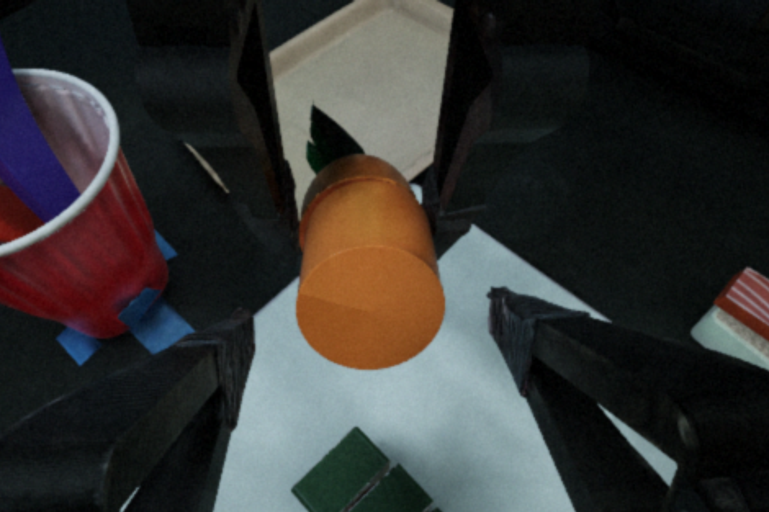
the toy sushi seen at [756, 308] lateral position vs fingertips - 19.3 centimeters to the right
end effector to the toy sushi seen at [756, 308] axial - 7.8 centimeters
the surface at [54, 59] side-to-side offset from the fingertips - 21.6 centimeters to the left
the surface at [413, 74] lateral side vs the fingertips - right
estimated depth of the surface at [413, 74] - 38.2 centimeters
